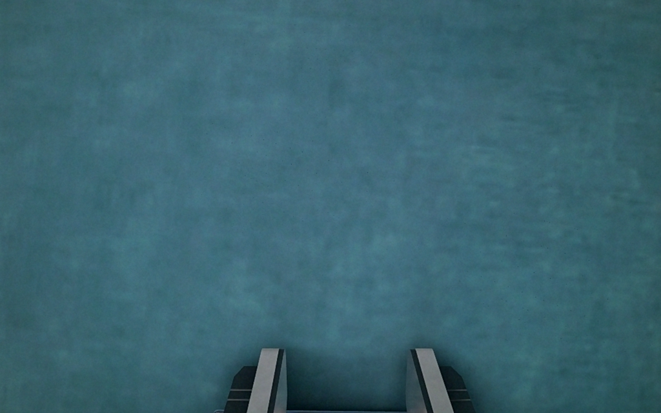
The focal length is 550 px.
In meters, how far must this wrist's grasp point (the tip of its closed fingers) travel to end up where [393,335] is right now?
0.024

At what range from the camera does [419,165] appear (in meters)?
0.178

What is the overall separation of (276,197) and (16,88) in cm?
9.3

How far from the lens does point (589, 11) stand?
0.176 m

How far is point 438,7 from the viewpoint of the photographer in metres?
0.177

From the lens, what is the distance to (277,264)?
179 millimetres

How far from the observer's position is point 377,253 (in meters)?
0.178

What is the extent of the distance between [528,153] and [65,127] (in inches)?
5.92

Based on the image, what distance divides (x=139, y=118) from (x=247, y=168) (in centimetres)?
3.9

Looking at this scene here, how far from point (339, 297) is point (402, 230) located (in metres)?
0.030

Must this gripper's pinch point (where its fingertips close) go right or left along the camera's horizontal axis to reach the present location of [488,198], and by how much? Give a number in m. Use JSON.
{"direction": "right", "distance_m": 0.046}

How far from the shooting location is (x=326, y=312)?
0.179 meters

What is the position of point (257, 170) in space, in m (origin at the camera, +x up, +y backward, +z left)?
(0.012, -0.179, 0.024)

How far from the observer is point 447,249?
0.178m

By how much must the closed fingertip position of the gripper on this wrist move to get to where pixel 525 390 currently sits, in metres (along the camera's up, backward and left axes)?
(-0.006, -0.014, -0.058)

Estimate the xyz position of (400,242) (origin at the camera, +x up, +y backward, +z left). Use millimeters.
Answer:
(-12, -178, -23)

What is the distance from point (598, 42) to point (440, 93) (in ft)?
0.173

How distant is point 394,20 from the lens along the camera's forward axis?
0.178 metres

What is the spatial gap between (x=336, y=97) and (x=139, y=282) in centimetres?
8.8

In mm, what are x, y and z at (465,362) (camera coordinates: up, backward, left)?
(-50, -178, -43)

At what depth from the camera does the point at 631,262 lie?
0.176m
